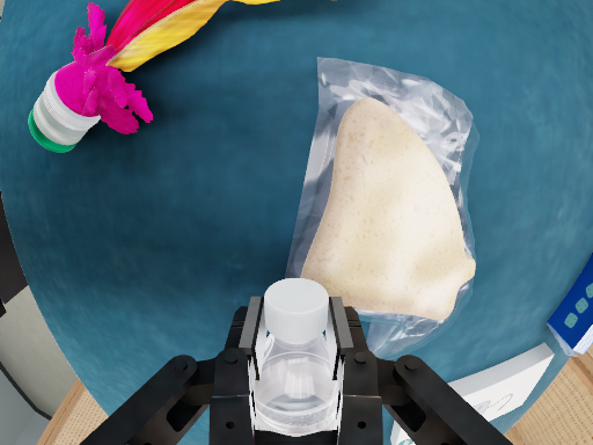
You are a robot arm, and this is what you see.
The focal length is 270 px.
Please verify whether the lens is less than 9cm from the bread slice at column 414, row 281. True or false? False.
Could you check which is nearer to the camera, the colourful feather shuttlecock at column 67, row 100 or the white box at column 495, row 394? colourful feather shuttlecock
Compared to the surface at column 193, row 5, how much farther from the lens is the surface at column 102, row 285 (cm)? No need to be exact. 9
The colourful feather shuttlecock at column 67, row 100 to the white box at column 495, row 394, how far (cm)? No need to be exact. 41
